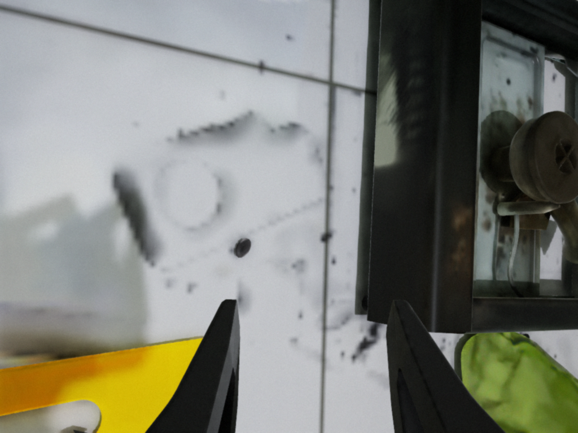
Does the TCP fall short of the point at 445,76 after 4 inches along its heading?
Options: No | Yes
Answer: Yes
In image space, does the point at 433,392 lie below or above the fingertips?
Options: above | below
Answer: below
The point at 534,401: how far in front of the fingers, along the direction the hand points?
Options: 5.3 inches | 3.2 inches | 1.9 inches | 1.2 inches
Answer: 5.3 inches
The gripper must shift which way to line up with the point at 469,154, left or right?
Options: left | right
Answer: right
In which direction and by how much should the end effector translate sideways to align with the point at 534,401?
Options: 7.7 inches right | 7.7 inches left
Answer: 7.7 inches right
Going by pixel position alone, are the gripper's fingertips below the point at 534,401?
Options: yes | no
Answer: no
